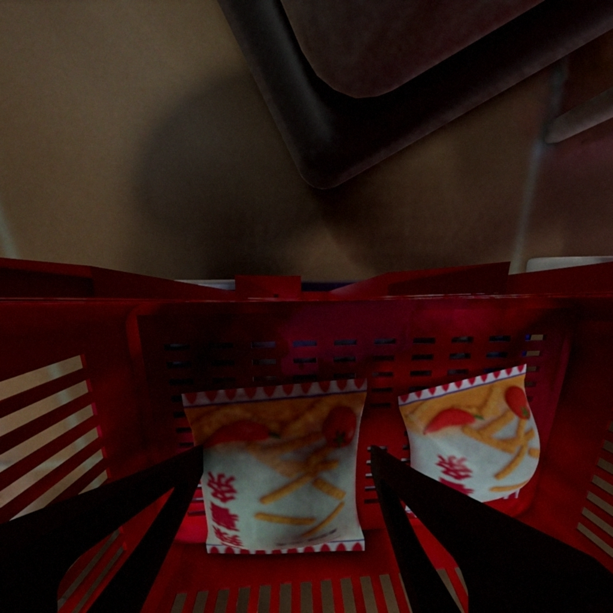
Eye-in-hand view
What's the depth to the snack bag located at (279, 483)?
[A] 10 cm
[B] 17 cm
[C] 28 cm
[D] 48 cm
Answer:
[A]
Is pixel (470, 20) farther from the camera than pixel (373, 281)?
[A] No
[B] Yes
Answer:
[B]
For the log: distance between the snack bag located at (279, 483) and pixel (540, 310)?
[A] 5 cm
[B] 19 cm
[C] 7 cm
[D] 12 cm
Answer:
[B]
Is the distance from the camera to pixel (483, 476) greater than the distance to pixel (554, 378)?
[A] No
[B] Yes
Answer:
[A]
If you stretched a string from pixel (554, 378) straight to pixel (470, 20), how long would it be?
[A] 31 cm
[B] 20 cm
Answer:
[B]
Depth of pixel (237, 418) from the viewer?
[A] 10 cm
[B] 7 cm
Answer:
[A]
